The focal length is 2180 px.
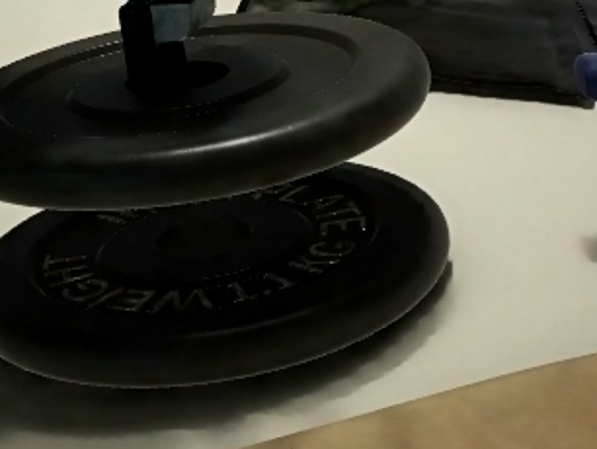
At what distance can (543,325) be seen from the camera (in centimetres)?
55.2

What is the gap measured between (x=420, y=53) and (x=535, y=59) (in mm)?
148

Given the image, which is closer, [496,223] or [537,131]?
[496,223]

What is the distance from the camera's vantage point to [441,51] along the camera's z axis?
0.726 meters

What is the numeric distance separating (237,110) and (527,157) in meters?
0.139

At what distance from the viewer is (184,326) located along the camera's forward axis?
54.2 centimetres

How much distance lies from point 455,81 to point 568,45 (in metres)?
0.039

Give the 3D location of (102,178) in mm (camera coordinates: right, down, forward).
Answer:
(-47, -11, 519)

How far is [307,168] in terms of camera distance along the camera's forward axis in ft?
1.727

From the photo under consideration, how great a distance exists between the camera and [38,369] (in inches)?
21.82

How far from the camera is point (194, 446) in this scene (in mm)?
517

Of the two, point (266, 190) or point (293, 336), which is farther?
point (266, 190)

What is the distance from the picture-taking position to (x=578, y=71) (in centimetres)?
58.2

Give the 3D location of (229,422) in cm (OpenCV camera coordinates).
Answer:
(-1.7, 4.8, 52.5)

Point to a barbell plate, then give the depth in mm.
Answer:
(41, 108), 573 mm

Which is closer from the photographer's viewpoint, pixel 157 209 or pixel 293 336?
pixel 293 336

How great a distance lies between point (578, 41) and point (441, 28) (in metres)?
0.047

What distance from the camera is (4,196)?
0.534m
